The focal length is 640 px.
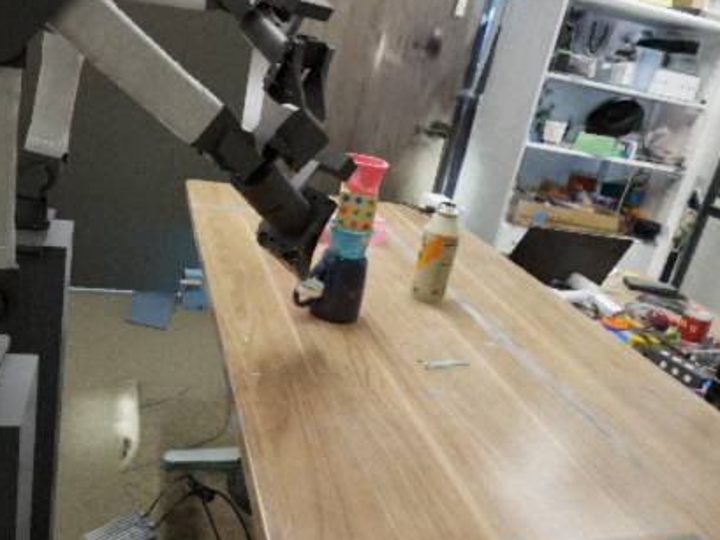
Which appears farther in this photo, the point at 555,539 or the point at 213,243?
the point at 213,243

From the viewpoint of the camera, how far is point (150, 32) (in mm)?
2463

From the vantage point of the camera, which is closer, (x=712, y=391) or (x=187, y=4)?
(x=187, y=4)

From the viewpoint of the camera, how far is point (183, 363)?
7.986ft

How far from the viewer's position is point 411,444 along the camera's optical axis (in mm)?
740

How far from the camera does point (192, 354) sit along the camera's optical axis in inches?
98.75

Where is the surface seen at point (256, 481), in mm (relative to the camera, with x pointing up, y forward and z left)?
(-207, 625, 102)

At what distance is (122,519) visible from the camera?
3.898ft

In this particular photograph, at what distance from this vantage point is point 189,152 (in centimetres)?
269.7

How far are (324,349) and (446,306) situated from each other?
327 millimetres

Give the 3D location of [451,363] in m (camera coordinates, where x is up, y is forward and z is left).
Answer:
(-0.137, 0.948, -0.134)

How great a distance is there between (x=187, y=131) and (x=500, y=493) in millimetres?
506

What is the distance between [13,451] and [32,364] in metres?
0.12

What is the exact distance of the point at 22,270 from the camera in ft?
3.44

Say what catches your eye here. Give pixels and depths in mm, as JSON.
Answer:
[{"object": "dark blue cup", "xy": [349, 277], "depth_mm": 969}, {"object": "wooden cube", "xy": [360, 210], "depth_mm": 940}, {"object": "bottle", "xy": [442, 243], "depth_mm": 1107}, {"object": "blue stacking cup", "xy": [349, 245], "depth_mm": 956}]

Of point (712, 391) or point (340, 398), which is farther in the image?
point (712, 391)

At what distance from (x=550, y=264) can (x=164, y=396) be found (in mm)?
1363

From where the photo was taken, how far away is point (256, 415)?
72.5cm
